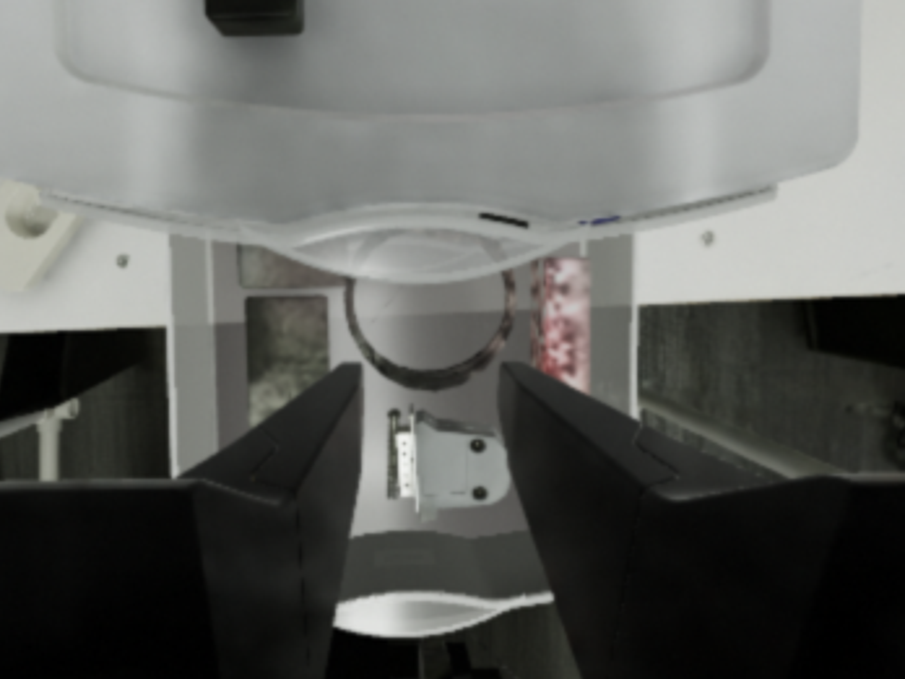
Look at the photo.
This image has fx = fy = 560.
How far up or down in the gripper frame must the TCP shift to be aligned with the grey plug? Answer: Down 2.9 in.
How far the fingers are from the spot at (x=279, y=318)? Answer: 4.5 in.
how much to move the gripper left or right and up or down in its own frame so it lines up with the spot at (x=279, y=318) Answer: Left 2.0 in, down 1.0 in.
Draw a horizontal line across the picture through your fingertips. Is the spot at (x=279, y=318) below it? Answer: No.
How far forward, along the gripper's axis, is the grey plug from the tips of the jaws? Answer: 2.9 in.
